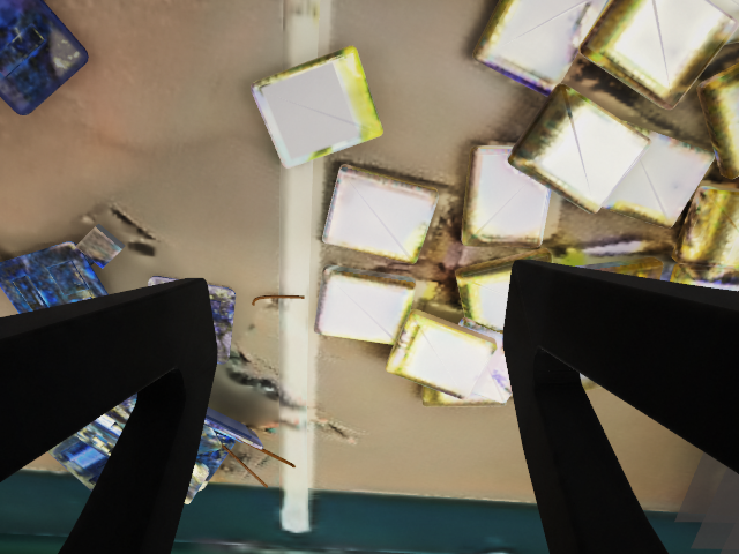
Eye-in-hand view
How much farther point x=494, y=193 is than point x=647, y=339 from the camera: 127 mm.
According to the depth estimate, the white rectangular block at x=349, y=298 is 185 mm from the camera.
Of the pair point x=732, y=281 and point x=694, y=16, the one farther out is point x=732, y=281.
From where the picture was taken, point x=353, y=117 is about 157 mm away.
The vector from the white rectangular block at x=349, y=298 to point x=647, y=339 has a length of 146 mm.
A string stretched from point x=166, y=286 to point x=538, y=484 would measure 51 mm.
